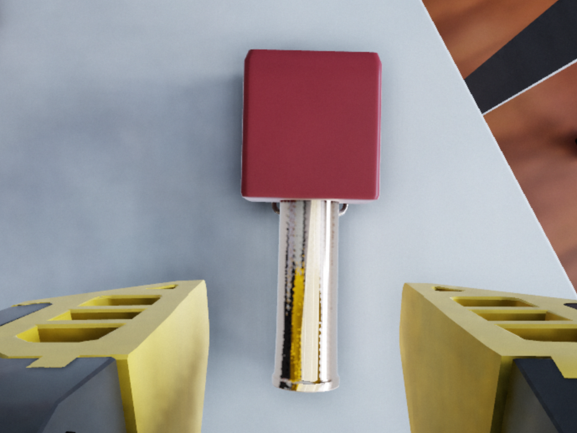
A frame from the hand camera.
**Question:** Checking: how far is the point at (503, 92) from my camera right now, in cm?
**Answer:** 58.5

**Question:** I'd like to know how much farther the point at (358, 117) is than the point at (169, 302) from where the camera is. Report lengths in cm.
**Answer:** 4.2

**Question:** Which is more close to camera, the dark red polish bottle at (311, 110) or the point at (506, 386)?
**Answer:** point at (506, 386)

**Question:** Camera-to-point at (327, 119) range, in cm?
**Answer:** 13.5

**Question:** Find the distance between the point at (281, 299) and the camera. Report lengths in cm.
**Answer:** 14.1

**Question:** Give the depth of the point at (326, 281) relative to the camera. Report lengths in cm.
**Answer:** 13.9

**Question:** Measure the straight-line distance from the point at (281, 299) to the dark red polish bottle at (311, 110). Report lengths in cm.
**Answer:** 4.3

